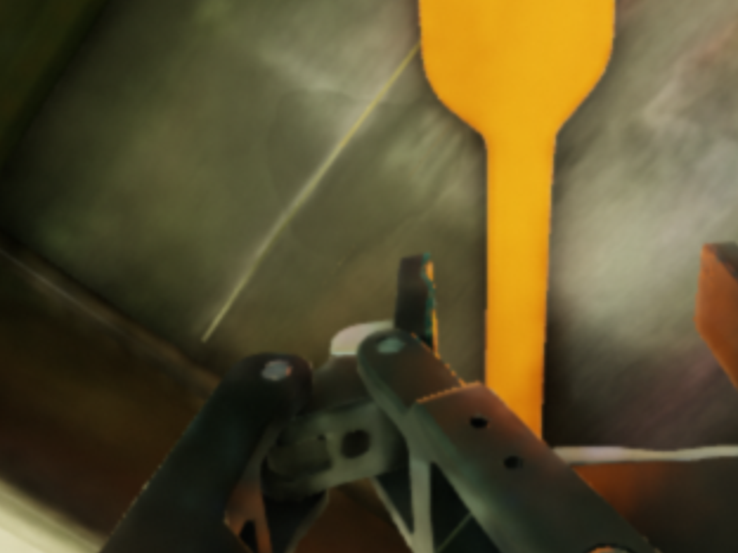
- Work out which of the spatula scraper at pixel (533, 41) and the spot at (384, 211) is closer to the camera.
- The spatula scraper at pixel (533, 41), it seems.
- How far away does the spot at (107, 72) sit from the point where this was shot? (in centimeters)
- About 23.2 cm from the camera.
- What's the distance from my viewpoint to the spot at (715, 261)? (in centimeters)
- About 14.9 cm.
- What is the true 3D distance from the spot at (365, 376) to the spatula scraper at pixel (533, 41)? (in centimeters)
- It's about 13.2 cm.
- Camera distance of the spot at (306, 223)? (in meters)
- Looks like 0.247 m.
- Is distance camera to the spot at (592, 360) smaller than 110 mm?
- no
